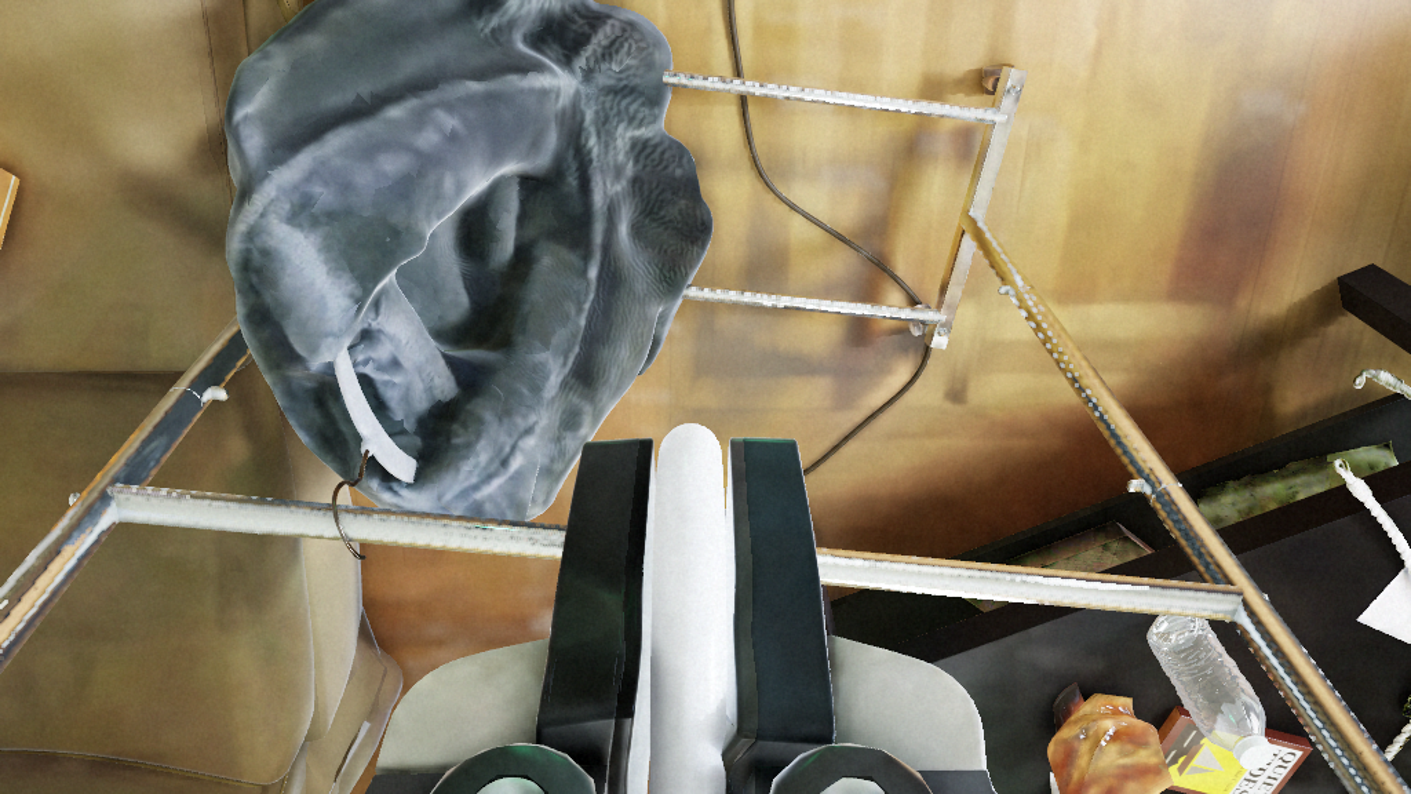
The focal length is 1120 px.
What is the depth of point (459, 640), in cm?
174.6
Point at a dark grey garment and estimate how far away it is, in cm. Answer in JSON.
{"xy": [465, 157], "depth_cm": 85.4}
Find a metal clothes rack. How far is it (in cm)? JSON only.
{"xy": [1353, 760], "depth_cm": 58.6}
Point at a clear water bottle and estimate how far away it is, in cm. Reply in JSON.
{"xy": [1216, 673], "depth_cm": 112.6}
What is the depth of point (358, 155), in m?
0.746
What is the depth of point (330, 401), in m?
0.769
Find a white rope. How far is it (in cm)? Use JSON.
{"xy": [1353, 485], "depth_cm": 113.7}
